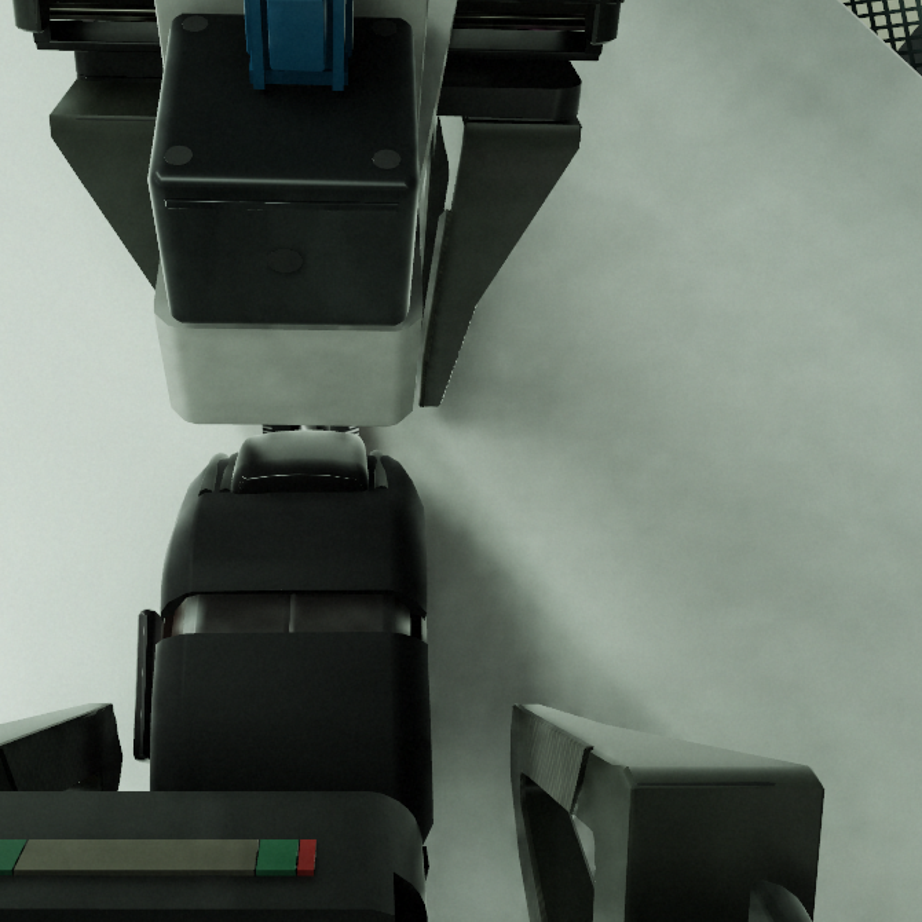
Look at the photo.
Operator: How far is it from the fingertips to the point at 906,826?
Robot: I estimate 0.134 m.
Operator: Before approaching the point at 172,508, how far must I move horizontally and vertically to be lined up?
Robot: Approximately 0.035 m to the left and 0.019 m up.
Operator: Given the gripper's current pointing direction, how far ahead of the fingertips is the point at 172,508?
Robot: 0.071 m more.
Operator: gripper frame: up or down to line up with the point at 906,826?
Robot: To aim directly at the point at 906,826, the end effector must shift, in its own frame, down.
